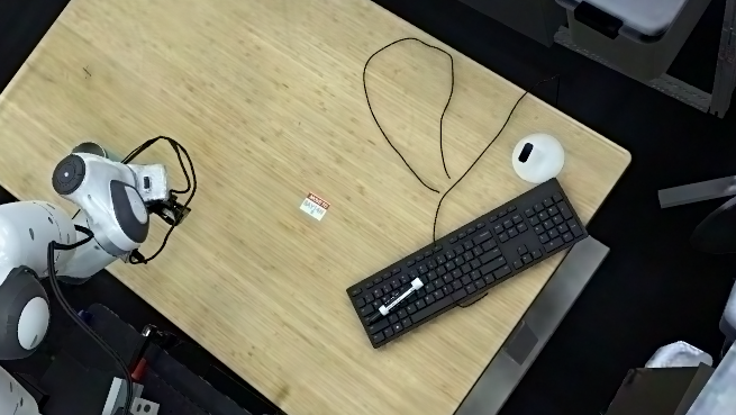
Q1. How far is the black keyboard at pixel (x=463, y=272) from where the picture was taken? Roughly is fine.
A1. Approx. 1.9 meters.

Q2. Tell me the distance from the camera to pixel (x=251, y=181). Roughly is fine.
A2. Approx. 2.1 meters.

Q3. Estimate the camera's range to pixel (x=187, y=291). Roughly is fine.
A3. Approx. 2.1 meters.

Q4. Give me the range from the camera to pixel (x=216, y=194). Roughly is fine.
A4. Approx. 2.1 meters.

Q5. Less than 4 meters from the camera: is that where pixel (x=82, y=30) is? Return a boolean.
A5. True

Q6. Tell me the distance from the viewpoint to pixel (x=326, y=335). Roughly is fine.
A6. Approx. 2.0 meters.

